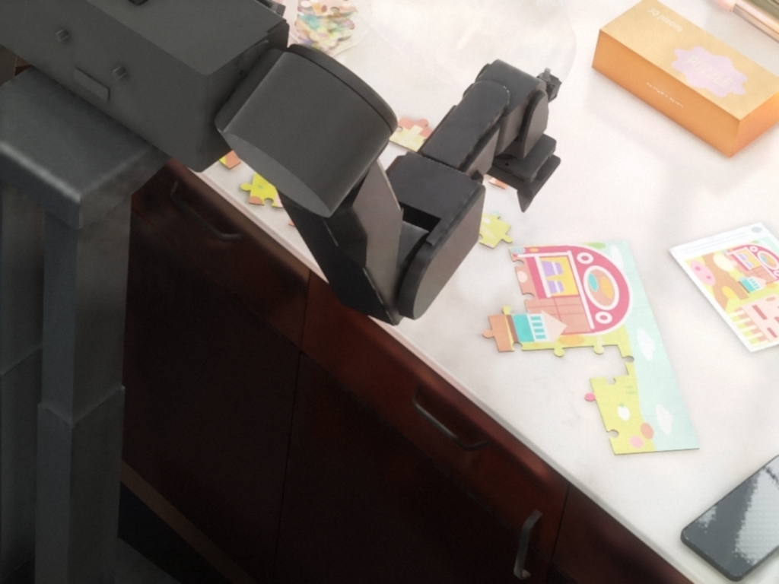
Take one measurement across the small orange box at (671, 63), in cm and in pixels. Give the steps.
True size ≈ 23.6 cm
Edge pixels: (608, 22), (770, 128)
Size in pixels = √((770 − 608)² + (128 − 22)²) = 194 px
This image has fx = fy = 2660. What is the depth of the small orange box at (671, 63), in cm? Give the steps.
Distance from the camera = focal length × true size ÷ size in pixels = 2660 × 23.6 ÷ 194 = 323.6 cm
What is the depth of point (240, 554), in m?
3.509
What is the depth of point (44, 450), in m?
2.620
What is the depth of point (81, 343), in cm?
249.2
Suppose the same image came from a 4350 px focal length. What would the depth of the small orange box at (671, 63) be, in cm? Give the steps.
Distance from the camera = focal length × true size ÷ size in pixels = 4350 × 23.6 ÷ 194 = 529.2 cm
